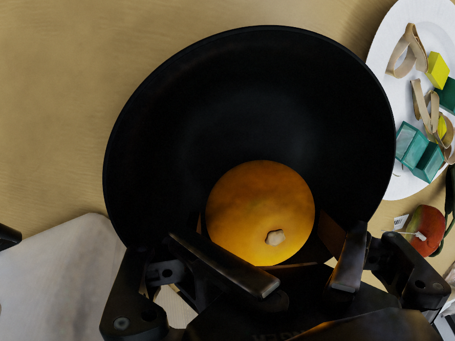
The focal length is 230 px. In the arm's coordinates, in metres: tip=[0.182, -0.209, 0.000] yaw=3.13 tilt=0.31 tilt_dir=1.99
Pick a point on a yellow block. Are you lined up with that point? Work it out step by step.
Yellow block: at (438, 76)
Where the gripper would land: (252, 197)
Offset right in the image ≈ 0.190 m
Offset up in the image ≈ 0.124 m
Image right, in the arm's axes = (cos(yaw), sin(yaw)) = (cos(3.13), sin(3.13)) = (-1.000, 0.012)
Image up, in the arm's axes = (-sin(yaw), cos(yaw)) = (-0.012, -1.000)
Move = offset right × image right + offset up × image up = 0.190 × (-1.000, 0.012) + 0.124 × (-0.012, -1.000) = (-0.191, -0.122) m
Goal = tip + move = (0.182, -0.209) + (-0.191, -0.122) = (-0.009, -0.331) m
Length of the move = √((-0.191)² + (-0.122)²) = 0.227 m
Lined up (within 0.02 m)? 0.227 ≥ 0.02, so no
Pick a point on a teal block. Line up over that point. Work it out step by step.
Teal block: at (448, 95)
Where the gripper would land: (252, 197)
Offset right in the image ≈ 0.209 m
Offset up in the image ≈ 0.108 m
Image right, in the arm's axes = (cos(yaw), sin(yaw)) = (cos(3.13), sin(3.13)) = (-1.000, 0.012)
Image up, in the arm's axes = (-sin(yaw), cos(yaw)) = (-0.012, -1.000)
Move = offset right × image right + offset up × image up = 0.209 × (-1.000, 0.012) + 0.108 × (-0.012, -1.000) = (-0.210, -0.105) m
Goal = tip + move = (0.182, -0.209) + (-0.210, -0.105) = (-0.028, -0.314) m
Length of the move = √((-0.210)² + (-0.105)²) = 0.235 m
Lined up already (within 0.02 m)? 0.235 ≥ 0.02, so no
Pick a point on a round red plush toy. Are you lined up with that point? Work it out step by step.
Round red plush toy: at (428, 234)
Where the gripper would land: (252, 197)
Offset right in the image ≈ 0.249 m
Offset up in the image ≈ -0.065 m
Image right, in the arm's axes = (cos(yaw), sin(yaw)) = (cos(3.13), sin(3.13)) = (-1.000, 0.012)
Image up, in the arm's axes = (-sin(yaw), cos(yaw)) = (-0.012, -1.000)
Move = offset right × image right + offset up × image up = 0.249 × (-1.000, 0.012) + (-0.065) × (-0.012, -1.000) = (-0.248, 0.068) m
Goal = tip + move = (0.182, -0.209) + (-0.248, 0.068) = (-0.066, -0.141) m
Length of the move = √((-0.248)² + 0.068²) = 0.257 m
Lined up (within 0.02 m)? 0.257 ≥ 0.02, so no
